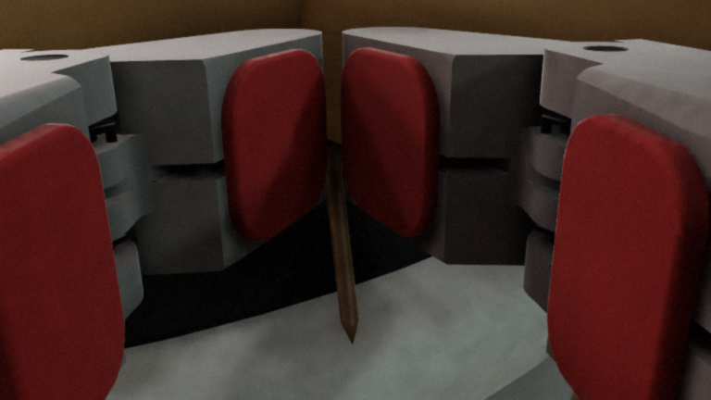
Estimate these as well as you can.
Input: I need to know: is the spot at <351, 59> nearer the camera than the spot at <140, 22> is? Answer in JSON.
Output: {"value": true}
Input: I need to know: is the spot at <413, 213> nearer the camera than the spot at <23, 77> is? Answer in JSON.
Output: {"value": false}
Input: I need to know: is the spot at <689, 300> nearer the camera than the spot at <174, 57> is? Answer in JSON.
Output: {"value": true}
Input: At what distance from the camera does the spot at <494, 361> appear, in cm? Answer in JSON.
Output: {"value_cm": 14.3}
Input: Kindly provide the distance between the spot at <174, 57> and the spot at <351, 59>. I need it in cm. Answer in JSON.
Output: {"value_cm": 3.5}
Input: What is the direct line distance between the spot at <140, 22> and the spot at <413, 213>, in cm? Answer in JSON.
Output: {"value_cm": 8.3}
